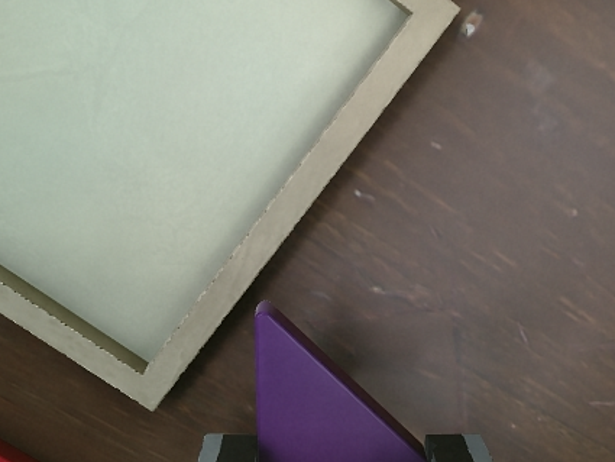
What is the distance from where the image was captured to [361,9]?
196 millimetres

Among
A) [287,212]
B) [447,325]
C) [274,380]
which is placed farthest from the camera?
[447,325]

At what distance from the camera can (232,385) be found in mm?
229

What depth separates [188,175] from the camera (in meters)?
0.208

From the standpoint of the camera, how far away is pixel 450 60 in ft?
0.664

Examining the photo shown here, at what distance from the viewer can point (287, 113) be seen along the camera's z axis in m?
0.204

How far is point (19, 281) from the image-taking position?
0.214 m

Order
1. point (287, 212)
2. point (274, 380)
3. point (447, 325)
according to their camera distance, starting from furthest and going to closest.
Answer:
point (447, 325), point (287, 212), point (274, 380)

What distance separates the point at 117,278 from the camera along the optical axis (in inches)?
8.52

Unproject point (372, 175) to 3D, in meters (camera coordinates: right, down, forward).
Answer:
(0.021, -0.017, 0.211)

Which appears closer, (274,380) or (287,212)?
(274,380)

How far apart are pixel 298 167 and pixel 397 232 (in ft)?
0.134

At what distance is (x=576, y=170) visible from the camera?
0.211 metres

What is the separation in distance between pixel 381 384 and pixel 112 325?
9.3 cm

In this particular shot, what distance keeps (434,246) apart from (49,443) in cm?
15.0

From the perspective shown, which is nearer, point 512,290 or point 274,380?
point 274,380

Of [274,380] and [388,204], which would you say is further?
[388,204]

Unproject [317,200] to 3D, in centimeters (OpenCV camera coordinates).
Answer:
(0.3, -1.0, 21.3)

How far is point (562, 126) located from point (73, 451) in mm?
198

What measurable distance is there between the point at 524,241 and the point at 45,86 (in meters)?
0.158

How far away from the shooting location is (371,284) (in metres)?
0.220

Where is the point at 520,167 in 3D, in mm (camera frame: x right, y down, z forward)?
(67, -20, 210)

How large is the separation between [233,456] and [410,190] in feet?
0.319
